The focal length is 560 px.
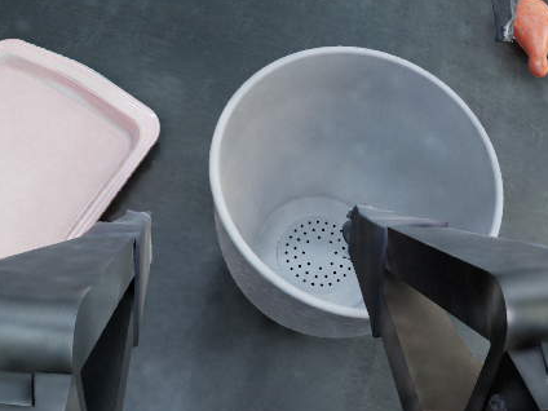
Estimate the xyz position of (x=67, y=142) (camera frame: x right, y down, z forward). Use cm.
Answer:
(-13.0, -3.8, 33.4)

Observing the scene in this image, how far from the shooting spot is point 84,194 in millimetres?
321

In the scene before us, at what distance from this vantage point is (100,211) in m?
0.306

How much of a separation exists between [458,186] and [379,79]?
0.210 feet

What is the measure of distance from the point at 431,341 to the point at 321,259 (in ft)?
0.670

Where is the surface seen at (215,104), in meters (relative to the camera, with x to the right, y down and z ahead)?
(-0.038, -0.066, 0.360)

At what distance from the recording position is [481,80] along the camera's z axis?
0.393 metres

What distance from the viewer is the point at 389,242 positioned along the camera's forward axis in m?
0.119

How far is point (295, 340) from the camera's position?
0.988ft

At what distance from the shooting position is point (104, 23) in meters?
0.380

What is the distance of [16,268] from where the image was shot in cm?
8.0

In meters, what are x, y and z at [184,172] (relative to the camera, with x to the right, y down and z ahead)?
(-0.055, -0.020, 0.336)

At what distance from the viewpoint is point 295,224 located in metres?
0.324

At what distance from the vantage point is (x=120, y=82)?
14.16 inches

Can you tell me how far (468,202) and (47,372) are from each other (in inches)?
8.68
